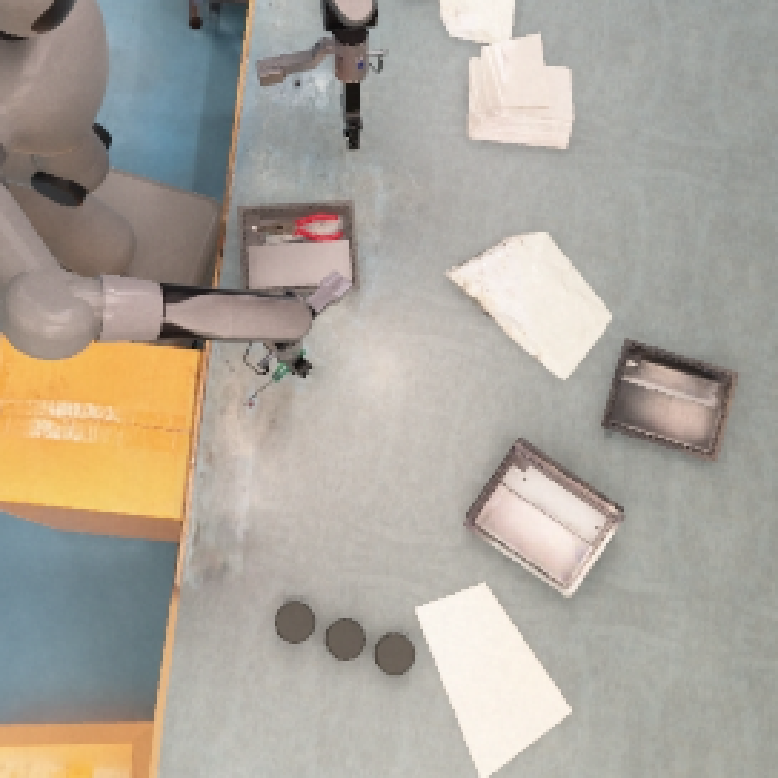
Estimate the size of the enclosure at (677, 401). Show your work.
Actual size ≈ 21.9 cm
Opposite edges: (612, 382), (727, 417)
Size in the image = √((727 − 612)² + (417 − 382)²) = 120 px
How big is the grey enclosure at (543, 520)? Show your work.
Actual size ≈ 21.8 cm
Opposite edges: (489, 484), (597, 556)
Size in the image = √((597 − 489)² + (556 − 484)²) = 130 px
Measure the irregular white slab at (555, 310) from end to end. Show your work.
Actual size ≈ 27.2 cm
Opposite edges: (487, 249), (594, 344)
Size in the image = √((594 − 487)² + (344 − 249)²) = 143 px
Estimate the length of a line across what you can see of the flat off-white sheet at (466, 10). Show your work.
Actual size ≈ 15.2 cm
Opposite edges: (440, 10), (511, 10)
Size in the image = 511 − 440 = 71 px
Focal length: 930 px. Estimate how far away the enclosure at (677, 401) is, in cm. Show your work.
Depth = focal length × actual size ÷ size in the image = 930 × 21.9 ÷ 120 = 169.7 cm
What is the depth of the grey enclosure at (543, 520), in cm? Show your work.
Depth = focal length × actual size ÷ size in the image = 930 × 21.8 ÷ 130 = 156.0 cm
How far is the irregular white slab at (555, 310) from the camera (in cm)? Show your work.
Depth = focal length × actual size ÷ size in the image = 930 × 27.2 ÷ 143 = 176.9 cm
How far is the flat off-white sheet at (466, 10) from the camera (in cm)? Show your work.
Depth = focal length × actual size ÷ size in the image = 930 × 15.2 ÷ 71 = 199.1 cm
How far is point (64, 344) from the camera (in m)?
1.208
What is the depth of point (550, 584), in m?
1.603
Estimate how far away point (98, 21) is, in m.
1.440
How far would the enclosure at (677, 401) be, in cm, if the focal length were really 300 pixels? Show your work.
Depth = focal length × actual size ÷ size in the image = 300 × 21.9 ÷ 120 = 54.8 cm
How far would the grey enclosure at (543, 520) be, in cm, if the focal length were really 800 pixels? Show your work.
Depth = focal length × actual size ÷ size in the image = 800 × 21.8 ÷ 130 = 134.2 cm
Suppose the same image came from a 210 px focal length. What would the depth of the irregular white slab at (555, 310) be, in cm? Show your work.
Depth = focal length × actual size ÷ size in the image = 210 × 27.2 ÷ 143 = 39.9 cm
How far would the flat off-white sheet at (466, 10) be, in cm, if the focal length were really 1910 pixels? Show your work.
Depth = focal length × actual size ÷ size in the image = 1910 × 15.2 ÷ 71 = 408.9 cm
